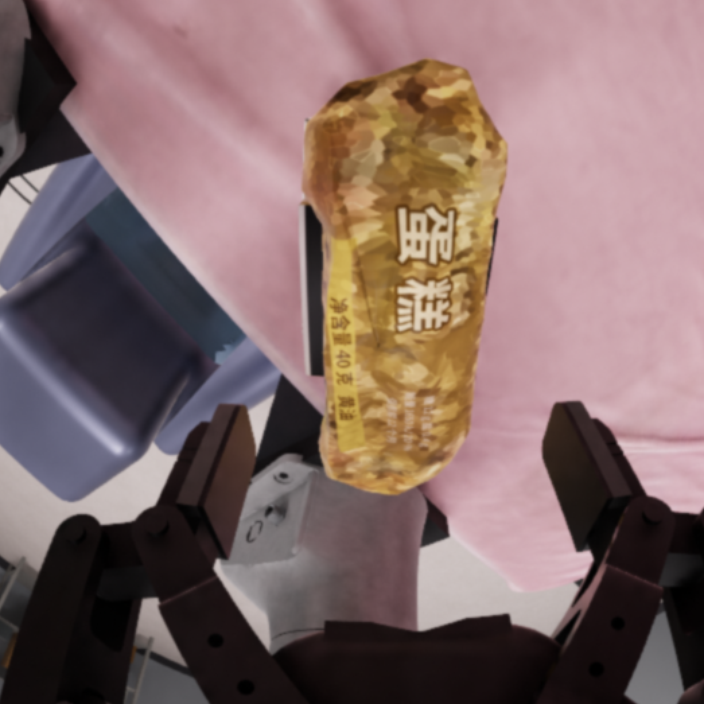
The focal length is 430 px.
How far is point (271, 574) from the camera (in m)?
0.280
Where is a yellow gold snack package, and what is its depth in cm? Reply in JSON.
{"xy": [397, 423], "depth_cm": 18.3}
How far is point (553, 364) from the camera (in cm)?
32.3
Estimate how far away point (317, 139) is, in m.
0.140
